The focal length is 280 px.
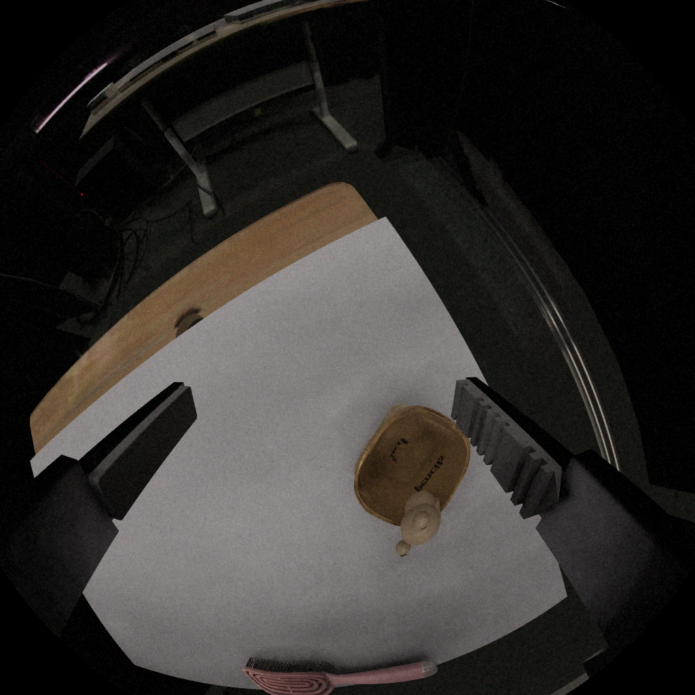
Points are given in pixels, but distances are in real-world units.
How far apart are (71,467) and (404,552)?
6.30 inches

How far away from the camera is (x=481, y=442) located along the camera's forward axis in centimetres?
6.0

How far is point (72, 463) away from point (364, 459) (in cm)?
15.1

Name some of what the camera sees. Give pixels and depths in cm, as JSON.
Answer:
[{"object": "brown bag-shaped holder", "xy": [427, 472], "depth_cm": 20.1}]

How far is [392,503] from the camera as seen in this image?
0.582 ft

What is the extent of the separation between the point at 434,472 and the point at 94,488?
8.14 inches

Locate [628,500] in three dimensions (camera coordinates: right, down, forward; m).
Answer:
(0.039, 0.022, 0.021)

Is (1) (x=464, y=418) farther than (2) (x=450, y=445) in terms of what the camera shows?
No

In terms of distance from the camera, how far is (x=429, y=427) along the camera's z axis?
8.54 inches

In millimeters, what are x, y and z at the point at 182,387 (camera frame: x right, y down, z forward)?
(-48, 11, 72)

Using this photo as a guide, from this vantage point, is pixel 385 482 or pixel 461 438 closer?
pixel 461 438

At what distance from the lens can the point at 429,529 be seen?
12.6 centimetres

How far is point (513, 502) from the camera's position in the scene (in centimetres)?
4.4

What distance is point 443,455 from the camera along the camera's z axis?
19.7 centimetres

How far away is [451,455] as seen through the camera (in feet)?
0.596

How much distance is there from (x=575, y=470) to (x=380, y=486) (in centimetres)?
18.6

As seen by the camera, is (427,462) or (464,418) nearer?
(464,418)

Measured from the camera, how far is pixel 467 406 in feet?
0.226
